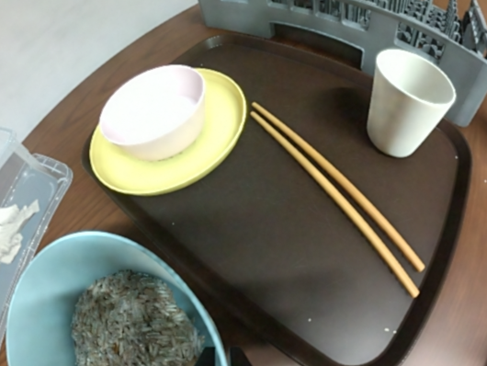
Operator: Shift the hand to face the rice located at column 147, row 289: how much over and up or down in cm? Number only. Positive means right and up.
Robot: (-3.6, +0.4)
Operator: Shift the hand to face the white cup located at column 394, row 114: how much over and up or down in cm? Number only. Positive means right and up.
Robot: (+14.2, +10.4)
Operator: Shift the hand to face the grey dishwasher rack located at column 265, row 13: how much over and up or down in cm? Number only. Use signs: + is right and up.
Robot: (+7.3, +27.0)
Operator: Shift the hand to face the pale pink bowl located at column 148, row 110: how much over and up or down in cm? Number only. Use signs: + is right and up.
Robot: (-8.7, +10.8)
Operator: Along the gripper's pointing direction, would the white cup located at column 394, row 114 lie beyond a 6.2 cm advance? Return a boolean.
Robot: true
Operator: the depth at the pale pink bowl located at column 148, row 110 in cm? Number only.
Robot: 29.4
